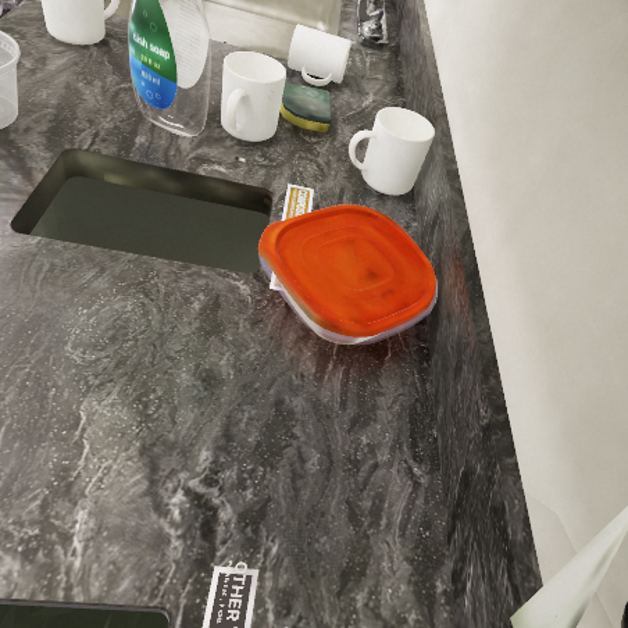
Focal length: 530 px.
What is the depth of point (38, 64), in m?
0.701
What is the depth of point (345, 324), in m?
0.471
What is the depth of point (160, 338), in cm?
47.1
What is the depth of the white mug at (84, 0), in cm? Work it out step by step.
Actual size ≈ 10.7 cm
Endpoints: (41, 0), (119, 0)
Apparent size = 119 - 41 = 78 px
Depth = focal length · actual size / apparent size = 530 · 10.7 / 78 = 72.7 cm
